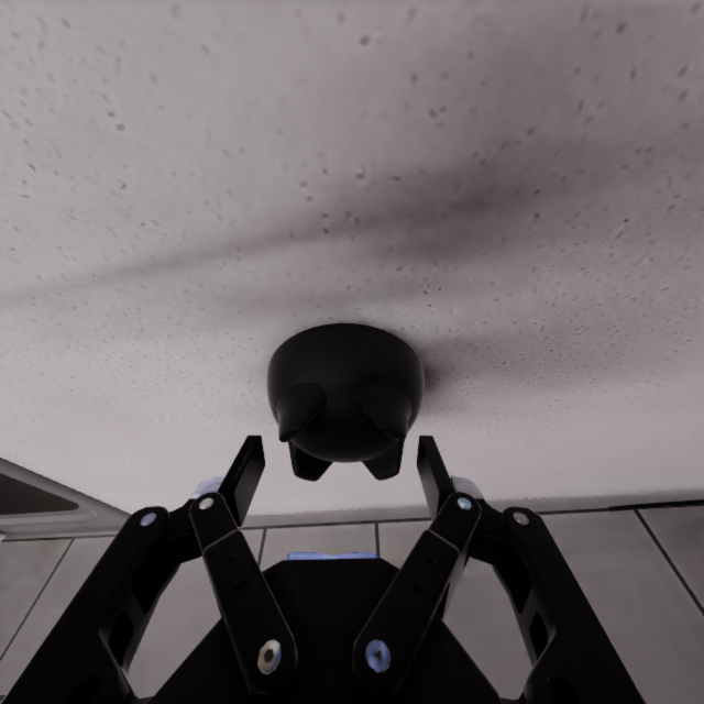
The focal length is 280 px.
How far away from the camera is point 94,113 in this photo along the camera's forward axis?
11.0 centimetres

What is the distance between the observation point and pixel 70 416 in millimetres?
258

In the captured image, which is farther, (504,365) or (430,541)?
(504,365)

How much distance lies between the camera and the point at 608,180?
0.126 metres

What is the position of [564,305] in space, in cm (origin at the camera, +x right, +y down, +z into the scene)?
(13.2, -2.9, 17.3)

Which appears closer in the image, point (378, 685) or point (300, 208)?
point (378, 685)

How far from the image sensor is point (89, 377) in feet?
0.723

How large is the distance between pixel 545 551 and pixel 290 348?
0.152 meters

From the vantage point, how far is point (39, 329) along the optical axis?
0.186 meters

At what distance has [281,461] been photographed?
0.324m

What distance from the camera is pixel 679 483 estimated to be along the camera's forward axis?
37.0cm

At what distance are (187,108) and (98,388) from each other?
22.8 centimetres

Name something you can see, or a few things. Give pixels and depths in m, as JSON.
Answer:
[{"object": "black bowl", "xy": [317, 375], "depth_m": 0.165}]

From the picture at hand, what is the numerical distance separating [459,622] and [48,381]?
21.34 inches

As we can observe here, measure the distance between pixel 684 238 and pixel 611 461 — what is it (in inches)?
11.43

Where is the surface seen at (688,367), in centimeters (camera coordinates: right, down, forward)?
(25.7, 1.2, 21.3)

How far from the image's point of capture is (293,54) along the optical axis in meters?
0.099

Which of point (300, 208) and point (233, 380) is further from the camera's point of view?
point (233, 380)
